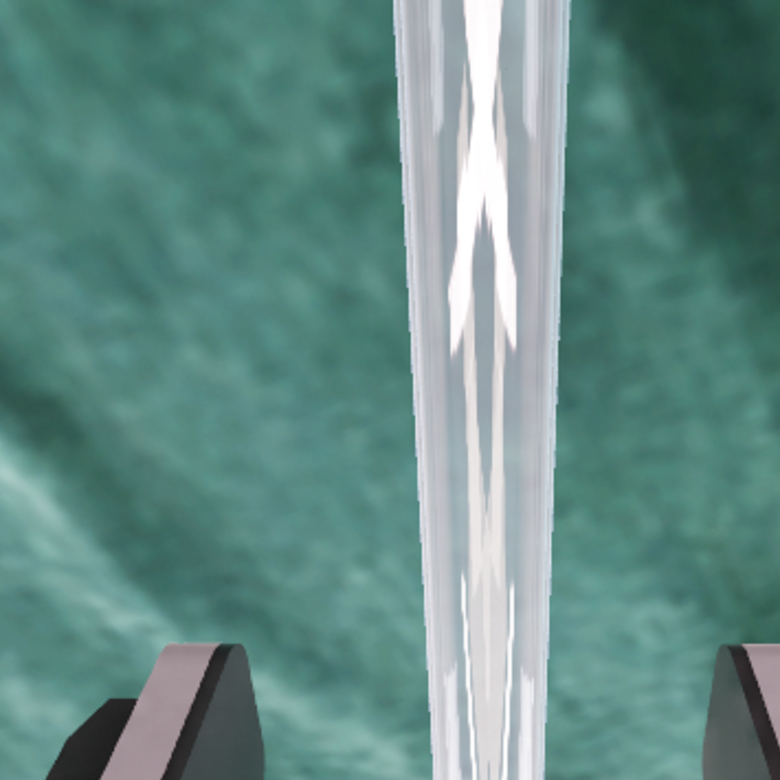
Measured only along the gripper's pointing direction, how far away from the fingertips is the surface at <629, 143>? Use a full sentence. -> Moving straight along its axis, the tool tip reaches the level of the surface at <629, 143> after 5.2 cm.
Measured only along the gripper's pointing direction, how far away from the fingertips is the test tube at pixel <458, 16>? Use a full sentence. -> Moving straight along its axis, the tool tip reaches the level of the test tube at pixel <458, 16> after 3.5 cm.
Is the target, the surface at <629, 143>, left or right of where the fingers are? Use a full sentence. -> Relative to the end effector, the surface at <629, 143> falls on the right.
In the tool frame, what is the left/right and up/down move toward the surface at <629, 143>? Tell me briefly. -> You'd move 1.8 cm to the right and 4.7 cm up.
